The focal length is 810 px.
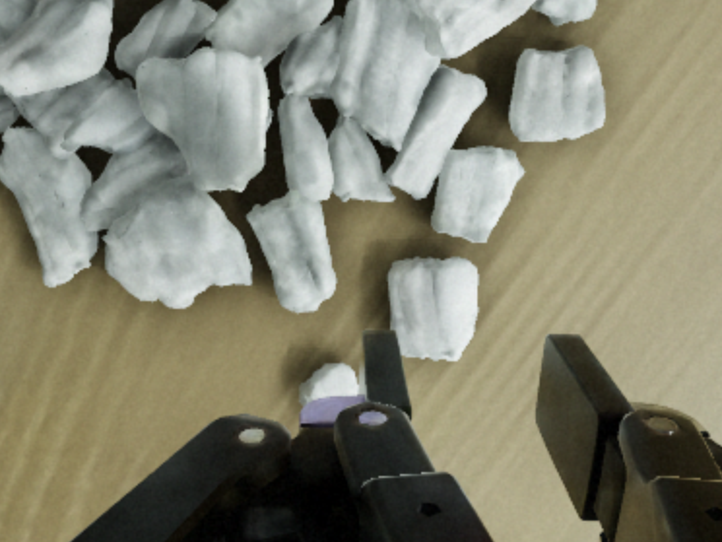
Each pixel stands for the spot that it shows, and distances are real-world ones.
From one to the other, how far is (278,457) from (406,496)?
2.5 centimetres

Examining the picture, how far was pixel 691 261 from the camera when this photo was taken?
0.227 m

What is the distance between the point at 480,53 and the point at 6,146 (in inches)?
4.70

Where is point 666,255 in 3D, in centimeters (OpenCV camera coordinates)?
(8.3, -0.4, 22.6)

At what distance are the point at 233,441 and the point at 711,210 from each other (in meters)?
0.159

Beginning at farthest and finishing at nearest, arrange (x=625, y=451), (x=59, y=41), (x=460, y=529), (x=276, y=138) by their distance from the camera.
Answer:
(x=276, y=138), (x=59, y=41), (x=625, y=451), (x=460, y=529)

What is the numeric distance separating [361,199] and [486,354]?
2.38 inches

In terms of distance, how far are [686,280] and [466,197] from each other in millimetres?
70

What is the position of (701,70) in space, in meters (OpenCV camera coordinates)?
(0.085, -0.050, 0.210)

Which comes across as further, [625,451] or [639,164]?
[639,164]

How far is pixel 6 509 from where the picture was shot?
24.3 cm

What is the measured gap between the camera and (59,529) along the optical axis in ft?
0.807

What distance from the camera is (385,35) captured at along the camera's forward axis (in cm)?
19.2

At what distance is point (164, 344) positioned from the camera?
22.7 centimetres

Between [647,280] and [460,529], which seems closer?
[460,529]

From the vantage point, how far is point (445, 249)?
22.2 cm

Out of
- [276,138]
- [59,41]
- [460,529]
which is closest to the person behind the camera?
[460,529]

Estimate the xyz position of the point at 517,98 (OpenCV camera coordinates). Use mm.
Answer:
(38, -42, 201)

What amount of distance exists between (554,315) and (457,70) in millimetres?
74

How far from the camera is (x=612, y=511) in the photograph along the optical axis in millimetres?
133

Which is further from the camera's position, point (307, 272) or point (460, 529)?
point (307, 272)

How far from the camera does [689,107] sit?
0.699 ft

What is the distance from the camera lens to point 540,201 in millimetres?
219
